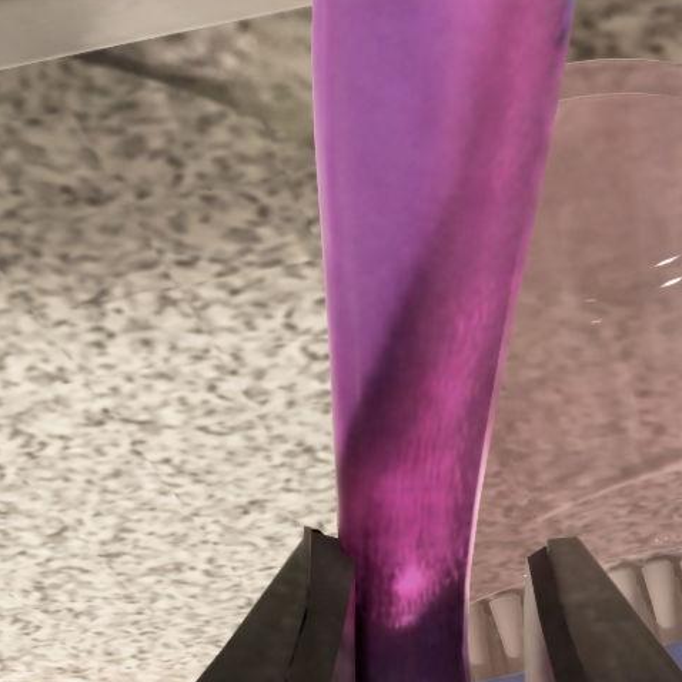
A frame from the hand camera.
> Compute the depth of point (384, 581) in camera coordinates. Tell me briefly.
About 13.8 cm.
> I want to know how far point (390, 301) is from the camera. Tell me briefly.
Its depth is about 13.0 cm.
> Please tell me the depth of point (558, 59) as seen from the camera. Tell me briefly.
Roughly 12.6 cm from the viewpoint.
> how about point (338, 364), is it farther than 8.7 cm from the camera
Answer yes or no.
yes
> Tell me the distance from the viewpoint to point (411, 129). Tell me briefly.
I'd say 12.5 cm.
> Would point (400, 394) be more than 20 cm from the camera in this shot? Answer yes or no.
no
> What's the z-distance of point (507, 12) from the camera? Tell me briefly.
About 12.3 cm.
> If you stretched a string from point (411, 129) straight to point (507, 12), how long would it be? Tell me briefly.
~1.1 cm
